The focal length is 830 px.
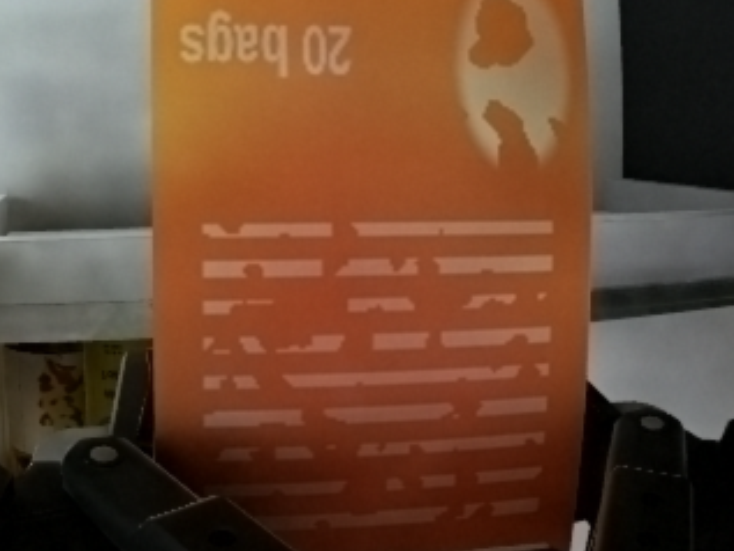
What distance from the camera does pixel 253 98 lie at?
0.12m

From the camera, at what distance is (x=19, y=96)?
62.3 cm

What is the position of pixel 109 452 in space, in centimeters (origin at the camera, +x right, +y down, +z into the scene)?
(-3.5, 2.5, 10.9)

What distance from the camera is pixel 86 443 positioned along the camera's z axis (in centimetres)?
11.2

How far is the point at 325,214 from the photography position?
0.12 metres

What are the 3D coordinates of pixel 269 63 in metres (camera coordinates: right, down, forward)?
(-0.014, -0.032, 0.121)

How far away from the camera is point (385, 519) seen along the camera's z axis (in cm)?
13.1

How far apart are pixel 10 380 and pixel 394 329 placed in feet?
1.59

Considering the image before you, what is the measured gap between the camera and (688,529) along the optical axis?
0.311 feet

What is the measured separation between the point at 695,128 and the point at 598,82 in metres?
0.13

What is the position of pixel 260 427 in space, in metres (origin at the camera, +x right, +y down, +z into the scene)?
(-0.016, 0.023, 0.125)

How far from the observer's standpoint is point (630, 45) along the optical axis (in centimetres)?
76.9

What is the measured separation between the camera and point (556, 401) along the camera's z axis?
136mm

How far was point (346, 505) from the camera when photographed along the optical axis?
129mm

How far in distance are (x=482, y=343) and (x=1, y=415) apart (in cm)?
50.1
